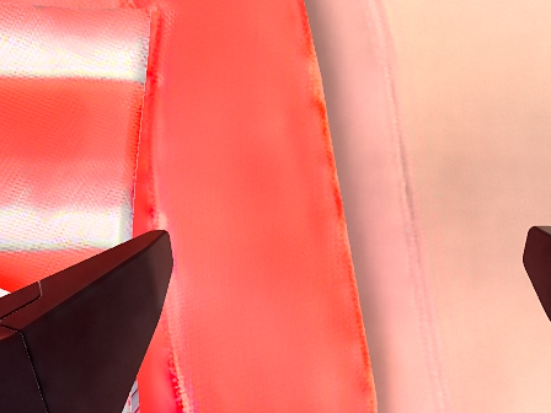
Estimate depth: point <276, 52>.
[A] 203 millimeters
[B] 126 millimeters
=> [A]
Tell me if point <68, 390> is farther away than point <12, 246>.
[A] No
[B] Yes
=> [A]
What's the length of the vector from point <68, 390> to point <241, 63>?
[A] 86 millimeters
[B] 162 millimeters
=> [B]
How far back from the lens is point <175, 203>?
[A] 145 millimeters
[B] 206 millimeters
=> [B]
